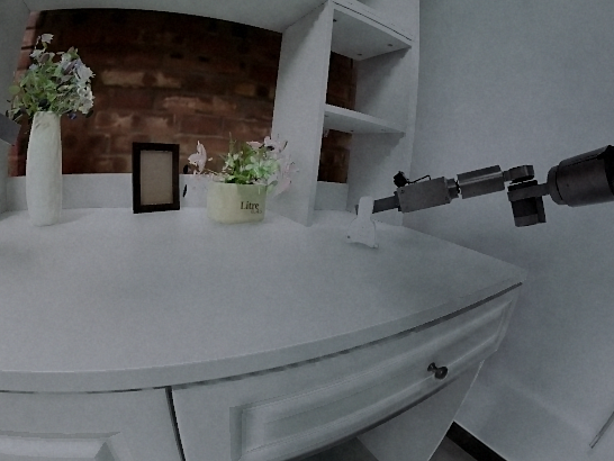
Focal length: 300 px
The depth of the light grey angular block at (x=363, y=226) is 50.6 cm.
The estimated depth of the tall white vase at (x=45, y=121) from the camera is 34.5 cm.
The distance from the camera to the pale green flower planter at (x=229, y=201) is 53.8 cm.
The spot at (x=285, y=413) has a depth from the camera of 22.7 cm.
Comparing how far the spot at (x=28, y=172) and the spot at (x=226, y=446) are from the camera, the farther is the spot at (x=28, y=172).
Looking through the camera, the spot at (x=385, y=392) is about 29.7 cm away.
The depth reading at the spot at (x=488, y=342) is 46.5 cm.
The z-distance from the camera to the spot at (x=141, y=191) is 56.7 cm.
